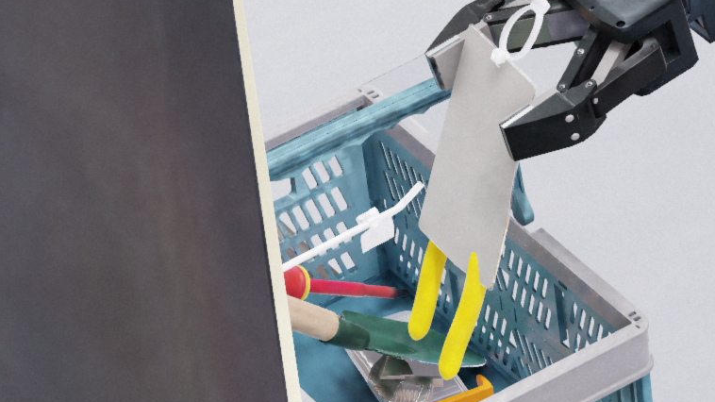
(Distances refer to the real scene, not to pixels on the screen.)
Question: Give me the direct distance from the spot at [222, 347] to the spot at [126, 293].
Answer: The vector from the spot at [222, 347] to the spot at [126, 293] has a length of 9 cm.

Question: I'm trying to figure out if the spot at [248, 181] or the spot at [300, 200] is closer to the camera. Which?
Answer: Of the spot at [248, 181] and the spot at [300, 200], the shallower in depth is the spot at [248, 181].

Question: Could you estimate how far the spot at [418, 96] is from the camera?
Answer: Relative to the camera, the spot at [418, 96] sits at a depth of 274 cm.

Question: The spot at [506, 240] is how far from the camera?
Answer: The range from the camera to the spot at [506, 240] is 284 cm.

